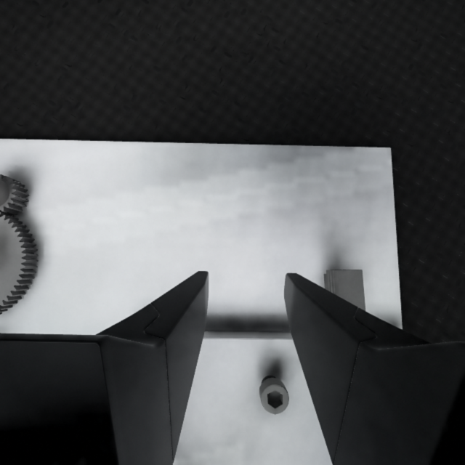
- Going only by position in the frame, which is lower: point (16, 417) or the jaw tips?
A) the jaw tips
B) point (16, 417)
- B
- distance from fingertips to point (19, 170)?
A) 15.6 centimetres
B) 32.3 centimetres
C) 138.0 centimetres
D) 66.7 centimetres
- A
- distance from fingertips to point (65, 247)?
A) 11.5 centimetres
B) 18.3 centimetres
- A
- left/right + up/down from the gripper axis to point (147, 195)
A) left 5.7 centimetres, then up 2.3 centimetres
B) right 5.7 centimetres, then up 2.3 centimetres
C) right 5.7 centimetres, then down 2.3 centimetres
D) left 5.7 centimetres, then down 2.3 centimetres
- A
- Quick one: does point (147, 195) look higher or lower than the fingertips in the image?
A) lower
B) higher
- B
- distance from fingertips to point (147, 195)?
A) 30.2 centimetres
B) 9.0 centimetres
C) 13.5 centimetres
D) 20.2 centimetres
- B
